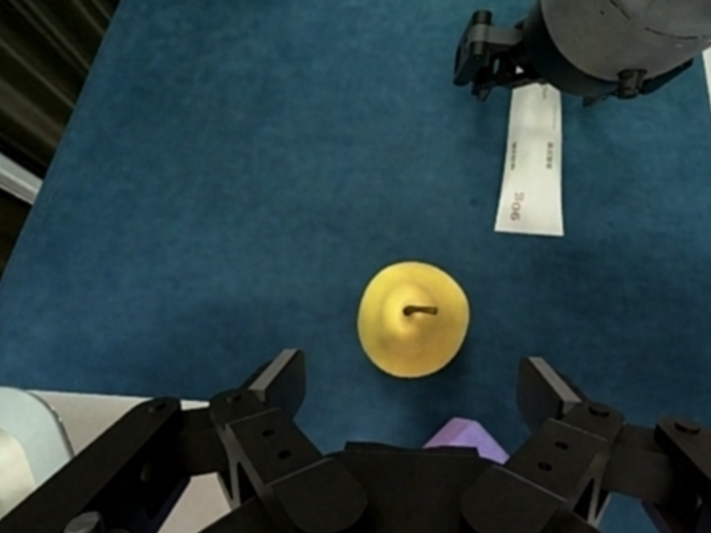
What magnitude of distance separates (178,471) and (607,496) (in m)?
0.113

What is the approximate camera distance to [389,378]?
0.869ft

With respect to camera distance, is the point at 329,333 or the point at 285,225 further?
the point at 285,225

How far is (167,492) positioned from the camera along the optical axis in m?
0.093

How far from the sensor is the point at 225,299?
0.307 metres

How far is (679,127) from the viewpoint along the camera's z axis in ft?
1.027

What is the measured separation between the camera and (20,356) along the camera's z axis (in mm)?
312

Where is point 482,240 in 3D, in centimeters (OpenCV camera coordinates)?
(10.8, -2.0, 29.7)

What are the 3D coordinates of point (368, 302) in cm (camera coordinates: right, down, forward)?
(1.0, 2.3, 22.1)

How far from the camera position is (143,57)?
0.423m

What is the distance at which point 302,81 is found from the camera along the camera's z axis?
1.264ft

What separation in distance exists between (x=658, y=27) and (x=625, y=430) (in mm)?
139

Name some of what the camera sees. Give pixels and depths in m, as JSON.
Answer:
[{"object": "white toothpaste tube", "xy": [524, 171], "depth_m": 0.302}, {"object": "yellow fruit", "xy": [429, 333], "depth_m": 0.186}]

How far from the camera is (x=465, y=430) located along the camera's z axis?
178 mm

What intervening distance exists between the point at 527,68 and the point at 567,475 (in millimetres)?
270

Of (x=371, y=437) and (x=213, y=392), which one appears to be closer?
(x=371, y=437)

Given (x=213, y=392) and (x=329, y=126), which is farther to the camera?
(x=329, y=126)

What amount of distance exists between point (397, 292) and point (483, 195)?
0.172 metres
